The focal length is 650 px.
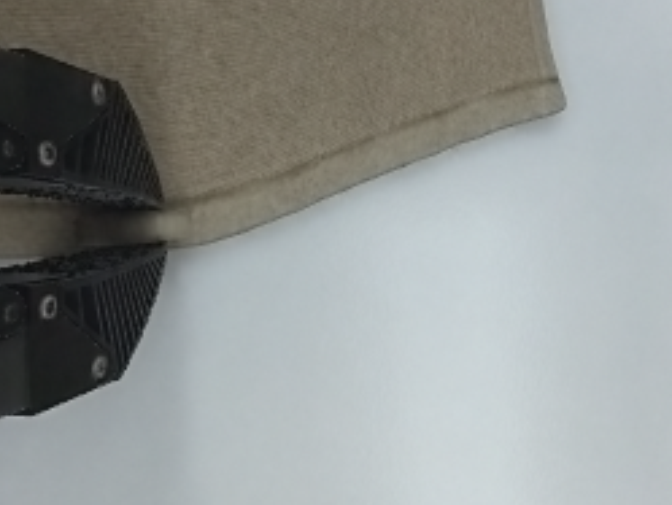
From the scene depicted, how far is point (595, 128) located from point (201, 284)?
0.674 ft

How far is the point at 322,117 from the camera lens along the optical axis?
0.768 feet

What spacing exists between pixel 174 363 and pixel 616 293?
216mm

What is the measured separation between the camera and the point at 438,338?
0.876 feet

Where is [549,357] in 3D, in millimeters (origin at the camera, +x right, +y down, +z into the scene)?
(98, 47, 296)

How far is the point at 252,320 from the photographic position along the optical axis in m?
0.230

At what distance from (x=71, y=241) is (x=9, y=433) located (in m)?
0.056

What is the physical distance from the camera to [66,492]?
8.07 inches

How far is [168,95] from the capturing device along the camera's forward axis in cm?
21.0

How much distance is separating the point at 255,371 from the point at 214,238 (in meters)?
0.048

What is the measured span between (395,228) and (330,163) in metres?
0.039

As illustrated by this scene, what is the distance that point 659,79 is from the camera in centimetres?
33.1

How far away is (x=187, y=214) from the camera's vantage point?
207 mm

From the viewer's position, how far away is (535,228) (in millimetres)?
291

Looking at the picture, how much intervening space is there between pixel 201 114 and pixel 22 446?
111 mm

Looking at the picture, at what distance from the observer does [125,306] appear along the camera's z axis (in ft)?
0.549

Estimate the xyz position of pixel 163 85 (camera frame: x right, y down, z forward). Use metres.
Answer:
(-0.055, -0.054, 0.209)

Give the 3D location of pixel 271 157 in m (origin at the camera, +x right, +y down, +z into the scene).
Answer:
(-0.022, -0.033, 0.225)
